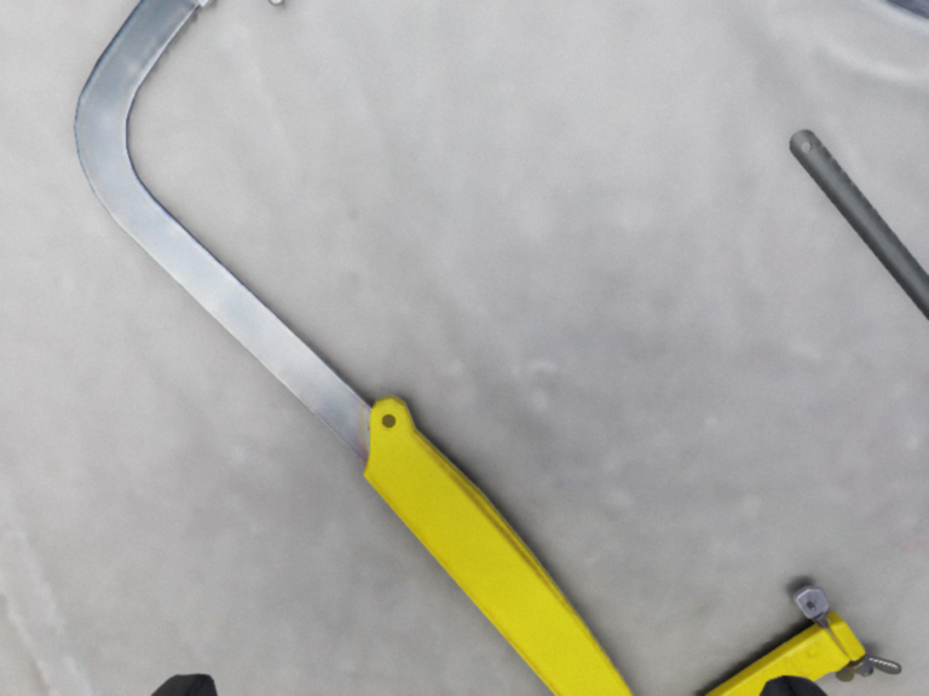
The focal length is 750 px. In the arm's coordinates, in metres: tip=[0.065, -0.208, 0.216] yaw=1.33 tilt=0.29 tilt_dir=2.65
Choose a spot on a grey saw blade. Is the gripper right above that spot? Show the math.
Grey saw blade: pixel (850, 208)
Where the gripper would land: (443, 362)
Error right in the image: about 0.152 m
Error up in the image: about 0.059 m
Image right, in the arm's axes = (cos(yaw), sin(yaw)) = (cos(1.33), sin(1.33)) = (0.238, 0.971)
Image up, in the arm's axes = (-sin(yaw), cos(yaw)) = (-0.971, 0.238)
Move = error right * image right + error up * image up = 0.152 * (0.238, 0.971) + 0.059 * (-0.971, 0.238) = (-0.021, 0.162) m
Target = tip + move = (0.065, -0.208) + (-0.021, 0.162) = (0.044, -0.046) m
Distance to move = sqrt((-0.021)^2 + 0.162^2) = 0.163 m
Lined up (within 0.02 m)? 0.163 >= 0.02, so no
